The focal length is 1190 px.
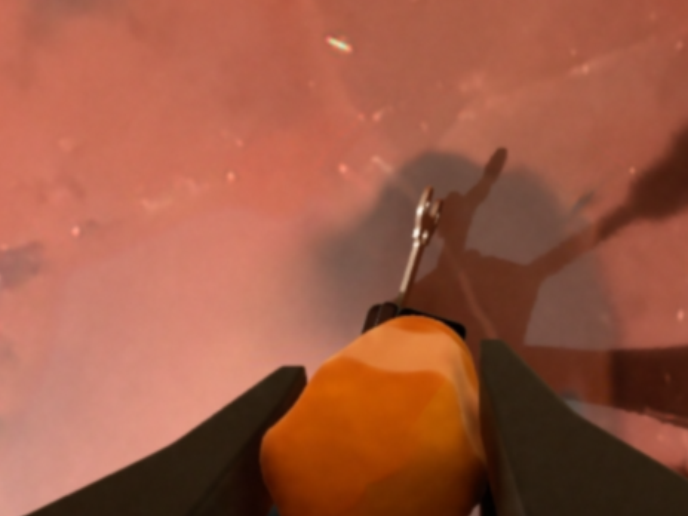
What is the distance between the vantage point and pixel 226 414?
0.118 metres

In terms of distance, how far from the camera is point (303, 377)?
13.7cm

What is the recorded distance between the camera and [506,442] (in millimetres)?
95

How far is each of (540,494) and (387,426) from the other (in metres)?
0.022

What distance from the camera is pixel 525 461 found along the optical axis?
8.9 centimetres

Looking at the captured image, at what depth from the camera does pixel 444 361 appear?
122 mm

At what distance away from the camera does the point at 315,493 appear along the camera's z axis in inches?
3.99

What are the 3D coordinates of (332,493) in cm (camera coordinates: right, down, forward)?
(-0.1, 2.0, 10.1)

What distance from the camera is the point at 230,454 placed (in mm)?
104

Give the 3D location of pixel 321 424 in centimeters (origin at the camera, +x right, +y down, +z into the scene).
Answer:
(-0.2, 1.4, 10.2)

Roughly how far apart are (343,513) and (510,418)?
0.054ft

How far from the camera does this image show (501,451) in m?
0.097
